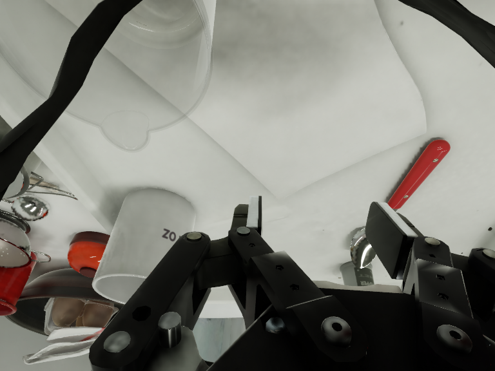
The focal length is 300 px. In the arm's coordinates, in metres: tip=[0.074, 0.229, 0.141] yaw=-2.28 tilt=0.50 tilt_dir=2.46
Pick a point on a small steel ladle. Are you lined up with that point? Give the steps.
Small steel ladle: at (26, 204)
Where the gripper would land: (300, 111)
Offset right in the picture ≈ -0.281 m
Offset up in the picture ≈ -0.135 m
Picture right, in the arm's axes = (cos(yaw), sin(yaw)) = (cos(-2.28), sin(-2.28)) = (-0.651, -0.759)
Picture up, in the arm's axes = (-sin(yaw), cos(yaw)) = (0.759, -0.651)
Move = offset right × picture right + offset up × picture up = -0.281 × (-0.651, -0.759) + (-0.135) × (0.759, -0.651) = (0.080, 0.301) m
New position = tip + move = (0.074, 0.229) + (0.080, 0.301) = (0.154, 0.530) m
Length of the move = √(0.080² + 0.301²) = 0.311 m
Lined up (within 0.02 m)? 0.311 ≥ 0.02, so no
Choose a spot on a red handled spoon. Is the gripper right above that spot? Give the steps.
Red handled spoon: at (411, 184)
Where the gripper would land: (300, 111)
Offset right in the picture ≈ 0.112 m
Offset up in the picture ≈ -0.072 m
Picture right, in the arm's axes = (cos(yaw), sin(yaw)) = (cos(-2.28), sin(-2.28)) = (-0.651, -0.759)
Picture up, in the arm's axes = (-sin(yaw), cos(yaw)) = (0.759, -0.651)
Move = offset right × picture right + offset up × picture up = 0.112 × (-0.651, -0.759) + (-0.072) × (0.759, -0.651) = (-0.128, -0.038) m
New position = tip + move = (0.074, 0.229) + (-0.128, -0.038) = (-0.054, 0.191) m
Length of the move = √((-0.128)² + (-0.038)²) = 0.134 m
Lined up (within 0.02 m)? 0.134 ≥ 0.02, so no
